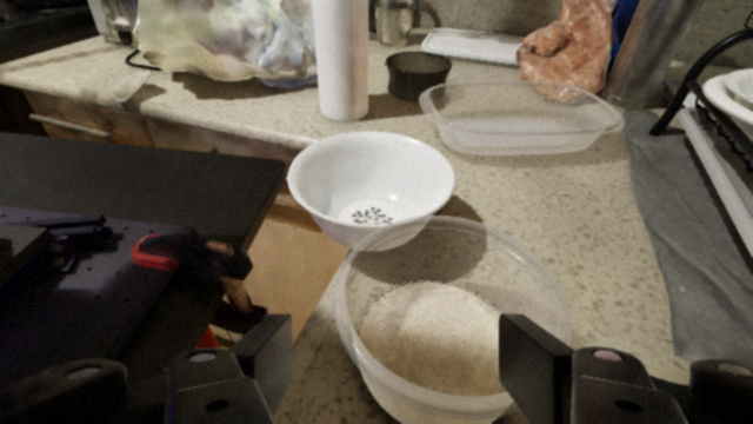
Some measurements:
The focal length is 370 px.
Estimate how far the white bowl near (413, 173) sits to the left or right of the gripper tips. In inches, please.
Right 1.3 inches.
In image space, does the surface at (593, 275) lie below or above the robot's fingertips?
Above.
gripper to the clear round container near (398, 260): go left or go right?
Right.
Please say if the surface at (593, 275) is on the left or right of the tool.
Right.
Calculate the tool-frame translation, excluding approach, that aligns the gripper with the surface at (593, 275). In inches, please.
Right 7.4 inches, then down 0.5 inches.
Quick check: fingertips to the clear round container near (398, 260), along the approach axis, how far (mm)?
163 millimetres.
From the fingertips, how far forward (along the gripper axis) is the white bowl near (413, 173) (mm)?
260 millimetres.
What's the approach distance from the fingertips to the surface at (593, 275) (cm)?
21.2 centimetres.
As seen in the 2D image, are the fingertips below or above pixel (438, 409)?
Above.
